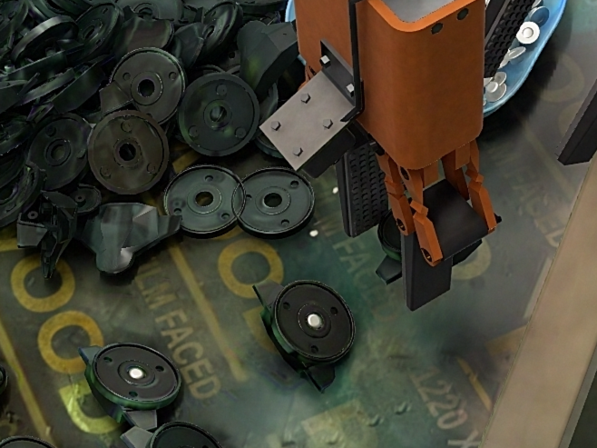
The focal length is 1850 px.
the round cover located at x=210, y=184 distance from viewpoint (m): 0.968
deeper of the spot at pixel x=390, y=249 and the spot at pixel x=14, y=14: spot at pixel x=14, y=14
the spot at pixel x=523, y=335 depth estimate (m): 0.904
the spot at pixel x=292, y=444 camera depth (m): 0.880
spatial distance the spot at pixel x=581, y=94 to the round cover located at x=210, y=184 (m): 0.205
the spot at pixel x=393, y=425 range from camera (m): 0.883
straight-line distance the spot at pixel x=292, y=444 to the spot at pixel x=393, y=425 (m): 0.049
